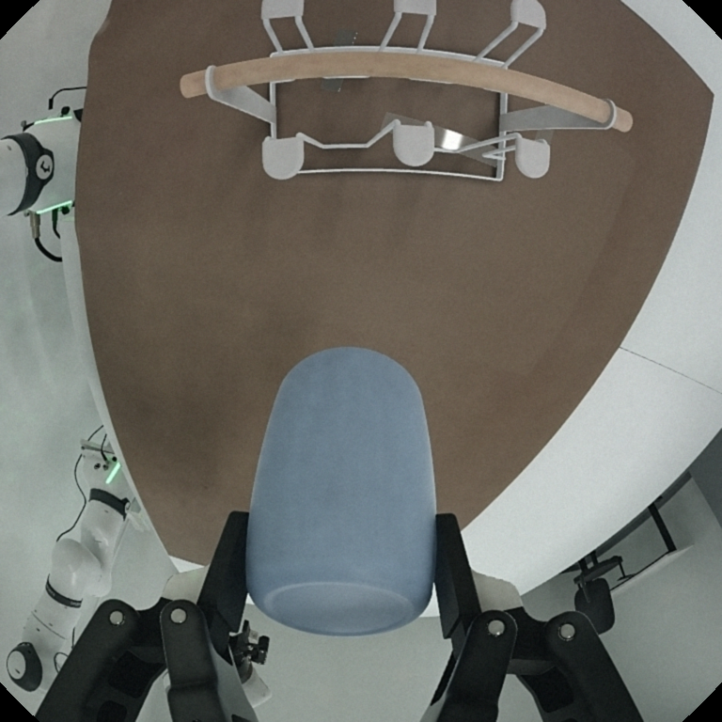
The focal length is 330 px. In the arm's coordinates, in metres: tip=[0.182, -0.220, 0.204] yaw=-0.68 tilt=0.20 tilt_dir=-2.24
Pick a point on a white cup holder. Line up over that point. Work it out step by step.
White cup holder: pixel (596, 115)
Where the gripper would land: (354, 258)
Offset right in the picture ≈ 0.137 m
Offset up in the picture ≈ 0.153 m
Picture right, in the arm's axes = (cos(yaw), sin(yaw)) = (cos(-0.68), sin(-0.68)) = (0.778, -0.629)
Picture up, in the arm's axes = (-sin(yaw), cos(yaw)) = (0.629, 0.778)
Move = offset right × picture right + offset up × picture up = 0.137 × (0.778, -0.629) + 0.153 × (0.629, 0.778) = (0.203, 0.033) m
Goal = tip + move = (0.182, -0.220) + (0.203, 0.033) = (0.385, -0.187) m
Distance to move = √(0.203² + 0.033²) = 0.206 m
Already lined up (within 0.02 m)? 0.206 ≥ 0.02, so no
